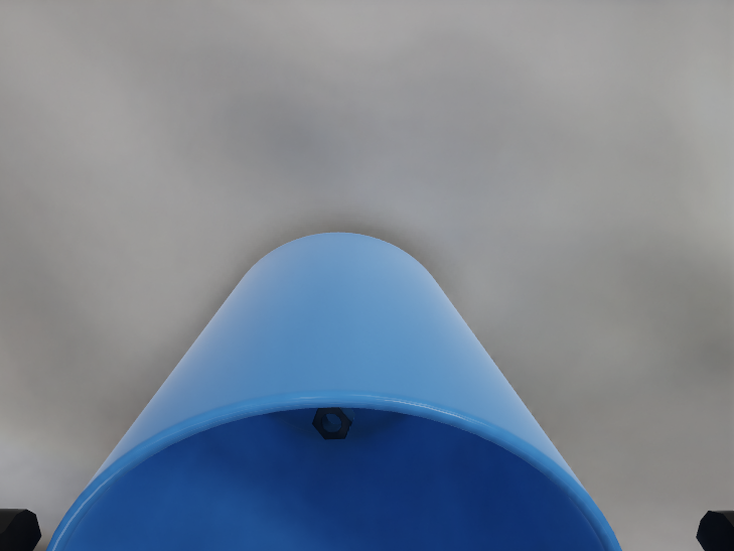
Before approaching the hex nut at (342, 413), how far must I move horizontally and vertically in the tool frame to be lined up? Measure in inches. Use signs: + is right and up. -0.1, -0.7
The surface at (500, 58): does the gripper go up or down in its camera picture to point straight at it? up
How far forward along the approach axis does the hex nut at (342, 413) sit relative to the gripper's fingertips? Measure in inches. 2.2
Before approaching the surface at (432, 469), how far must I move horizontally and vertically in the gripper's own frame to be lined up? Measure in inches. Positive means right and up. 0.6, -0.8
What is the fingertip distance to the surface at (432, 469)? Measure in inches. 1.9
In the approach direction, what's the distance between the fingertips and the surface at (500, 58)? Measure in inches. 2.8
